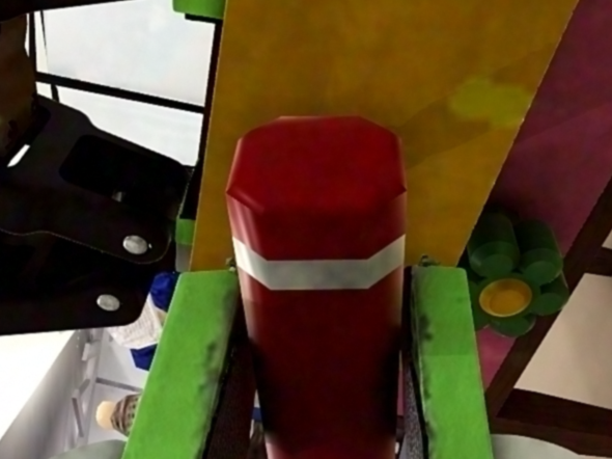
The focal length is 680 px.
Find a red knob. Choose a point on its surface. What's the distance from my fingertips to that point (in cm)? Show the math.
Where the fingertips would meet: pixel (335, 319), depth ≈ 9.7 cm
Red knob: pixel (301, 187), depth ≈ 6.5 cm
Forward = object depth - fingertip depth = 6.5 - 9.7 = -3.2 cm
Right of the fingertips ≈ -0.2 cm
Down from the fingertips ≈ -1.6 cm
Distance = √(forward² + right² + down²) = √((-3.2)² + (-0.2)² + (-1.6)²) = 3.6 cm
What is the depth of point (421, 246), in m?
0.134
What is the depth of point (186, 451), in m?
0.067
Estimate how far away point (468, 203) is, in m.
0.127
